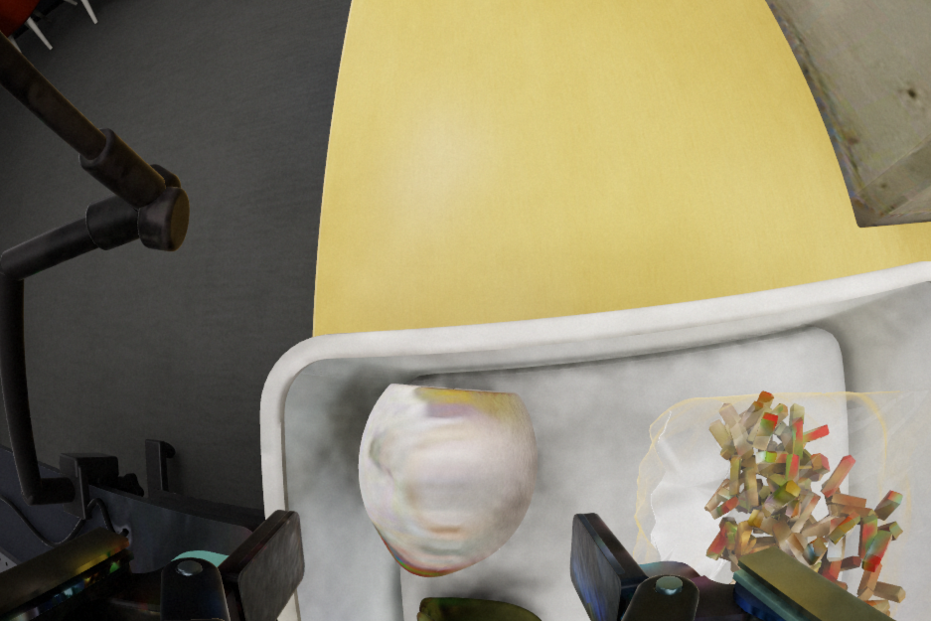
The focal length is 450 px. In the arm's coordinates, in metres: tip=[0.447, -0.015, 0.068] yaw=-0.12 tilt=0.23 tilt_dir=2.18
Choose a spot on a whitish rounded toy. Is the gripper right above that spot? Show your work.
Whitish rounded toy: at (414, 486)
Spot straight below the gripper: (440, 532)
Gap right in the picture ≈ -0.007 m
Gap up in the picture ≈ 0.014 m
Picture right, in the arm's axes = (cos(yaw), sin(yaw)) = (cos(-0.12), sin(-0.12)) = (0.993, -0.120)
Picture up, in the arm's axes = (-sin(yaw), cos(yaw)) = (0.120, 0.993)
Move = gap right × picture right + gap up × picture up = -0.007 × (0.993, -0.120) + 0.014 × (0.120, 0.993) = (-0.005, 0.015) m
New position = tip + move = (0.447, -0.015) + (-0.005, 0.015) = (0.442, 0.000) m
Length of the move = √((-0.005)² + 0.015²) = 0.016 m
Lined up (within 0.02 m)? 0.016 < 0.02, so yes
